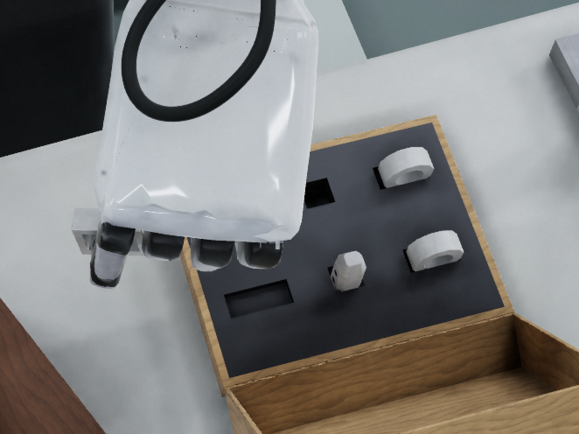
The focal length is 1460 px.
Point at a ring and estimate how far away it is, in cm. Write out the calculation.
Position in the image: (420, 251)
Edges: (408, 256), (459, 243)
Size in pixels = √((459 − 408)² + (256 − 243)²) = 53 px
Real size ≈ 2.6 cm
Depth = focal length × real size ÷ size in pixels = 1460 × 2.6 ÷ 53 = 71.6 cm
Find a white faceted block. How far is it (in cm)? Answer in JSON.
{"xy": [350, 268], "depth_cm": 71.5}
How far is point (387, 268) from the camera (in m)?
0.740
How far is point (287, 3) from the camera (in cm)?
54.9
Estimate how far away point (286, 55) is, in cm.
54.8
